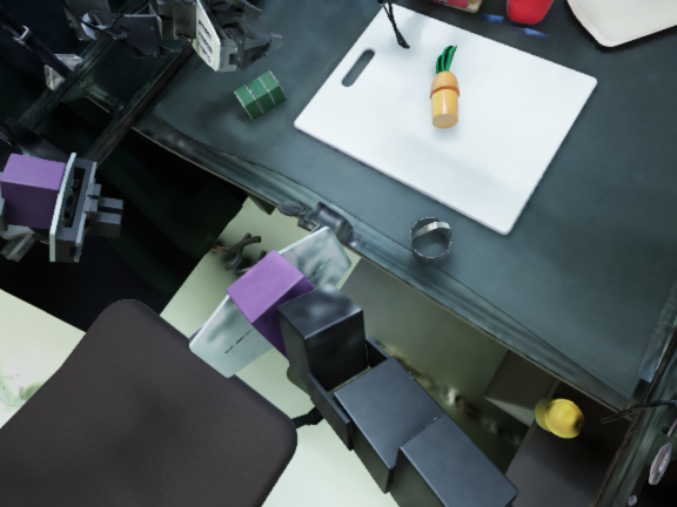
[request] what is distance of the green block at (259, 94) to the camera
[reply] ~24.2 inches
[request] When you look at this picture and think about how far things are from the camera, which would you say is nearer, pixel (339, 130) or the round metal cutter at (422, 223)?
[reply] the round metal cutter at (422, 223)
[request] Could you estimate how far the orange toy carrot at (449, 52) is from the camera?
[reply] ~22.9 inches
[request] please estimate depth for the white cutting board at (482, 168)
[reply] ~21.4 inches
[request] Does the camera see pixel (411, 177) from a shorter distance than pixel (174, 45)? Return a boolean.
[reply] true
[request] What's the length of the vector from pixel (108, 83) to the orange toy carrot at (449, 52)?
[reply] ~23.8 inches
